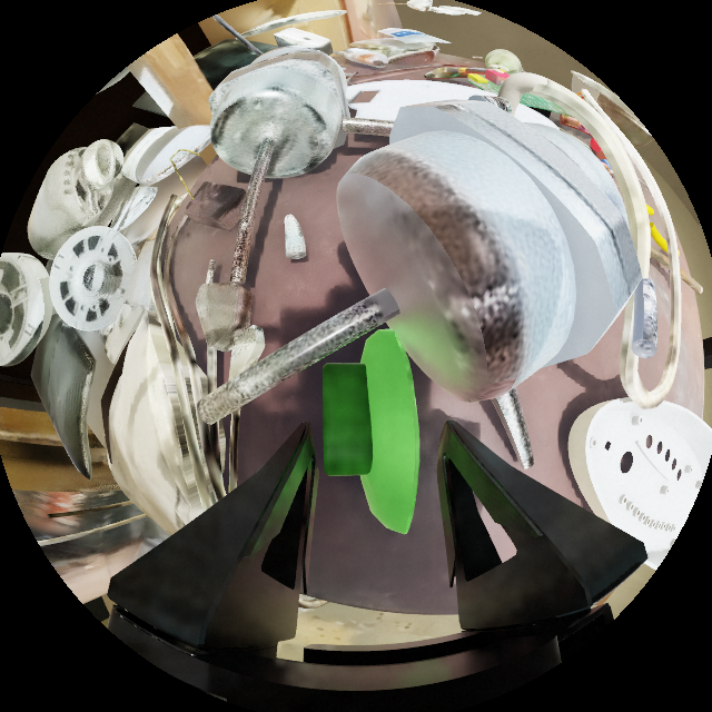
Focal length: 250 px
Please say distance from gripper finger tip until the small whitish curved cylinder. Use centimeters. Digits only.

9.1

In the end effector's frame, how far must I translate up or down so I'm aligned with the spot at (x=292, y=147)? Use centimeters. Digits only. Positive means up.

12.1

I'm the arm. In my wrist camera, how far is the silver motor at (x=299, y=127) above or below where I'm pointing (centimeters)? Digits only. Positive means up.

12.9

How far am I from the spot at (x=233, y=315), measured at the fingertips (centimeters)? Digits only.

8.4

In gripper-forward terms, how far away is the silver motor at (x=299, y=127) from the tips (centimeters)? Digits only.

8.0

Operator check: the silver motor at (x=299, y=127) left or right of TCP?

left

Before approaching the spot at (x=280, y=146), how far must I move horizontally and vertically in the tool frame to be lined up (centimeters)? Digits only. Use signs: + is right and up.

(-5.2, 12.2)

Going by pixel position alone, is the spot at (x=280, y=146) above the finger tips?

yes

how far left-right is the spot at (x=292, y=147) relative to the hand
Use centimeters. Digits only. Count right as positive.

-4.5

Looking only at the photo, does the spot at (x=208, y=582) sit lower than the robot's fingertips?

yes

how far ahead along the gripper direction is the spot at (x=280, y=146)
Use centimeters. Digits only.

9.2

